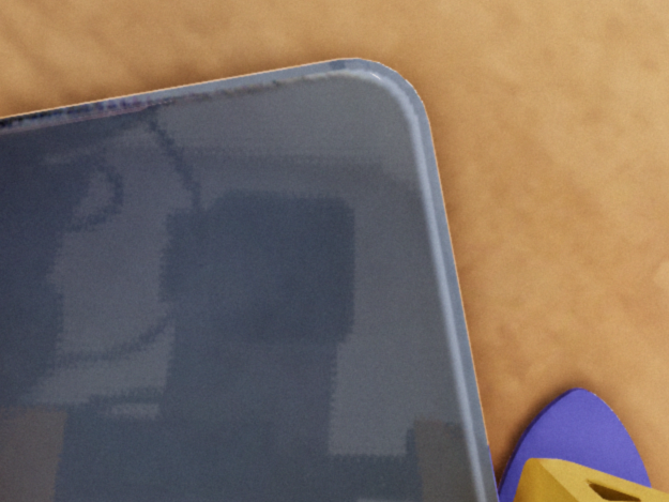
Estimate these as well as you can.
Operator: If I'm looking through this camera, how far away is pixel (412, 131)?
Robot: around 9.2 centimetres
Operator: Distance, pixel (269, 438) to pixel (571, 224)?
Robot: around 7.2 centimetres
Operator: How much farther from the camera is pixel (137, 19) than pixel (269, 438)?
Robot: around 2.3 centimetres
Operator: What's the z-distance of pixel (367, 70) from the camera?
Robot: around 9.2 centimetres
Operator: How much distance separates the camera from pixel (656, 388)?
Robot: around 13.0 centimetres
